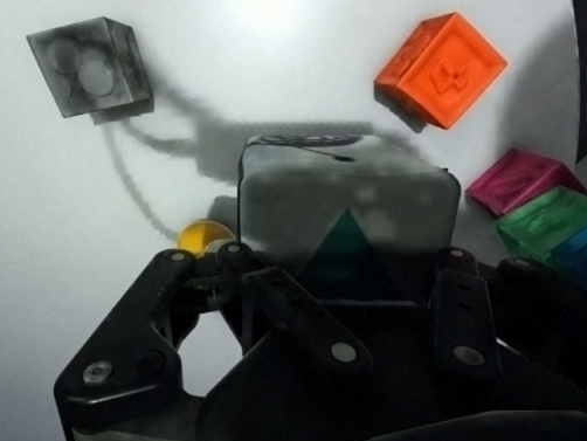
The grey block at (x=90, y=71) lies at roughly 211 millimetres from the camera.
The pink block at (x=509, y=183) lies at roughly 304 millimetres from the camera.
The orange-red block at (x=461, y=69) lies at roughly 239 millimetres from the camera.
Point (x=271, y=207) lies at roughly 112 millimetres from the camera.
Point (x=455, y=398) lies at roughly 70 millimetres from the camera.
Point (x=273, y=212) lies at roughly 113 millimetres from the camera.
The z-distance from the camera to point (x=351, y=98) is 289 millimetres.
